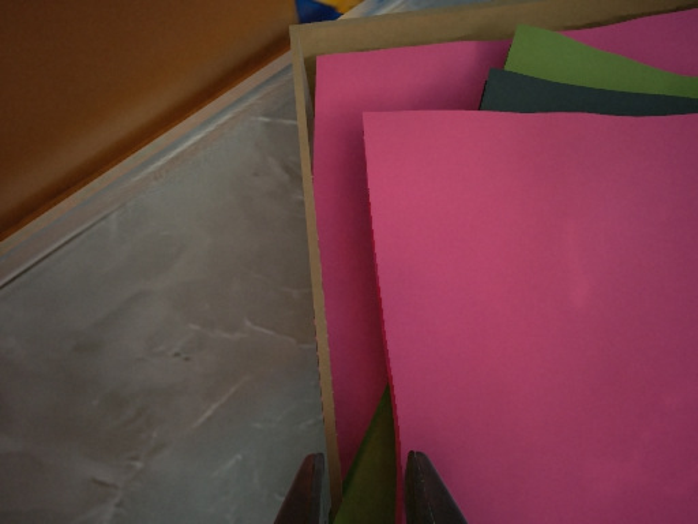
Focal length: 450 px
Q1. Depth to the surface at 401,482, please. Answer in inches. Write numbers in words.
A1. Four inches.

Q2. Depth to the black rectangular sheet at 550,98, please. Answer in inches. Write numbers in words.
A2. Five inches.

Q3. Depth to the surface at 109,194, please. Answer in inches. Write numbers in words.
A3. Eight inches.

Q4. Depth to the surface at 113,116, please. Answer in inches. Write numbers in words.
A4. Nine inches.

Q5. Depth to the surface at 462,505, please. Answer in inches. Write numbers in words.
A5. Four inches.

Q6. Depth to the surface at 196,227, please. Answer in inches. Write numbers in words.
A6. Eight inches.

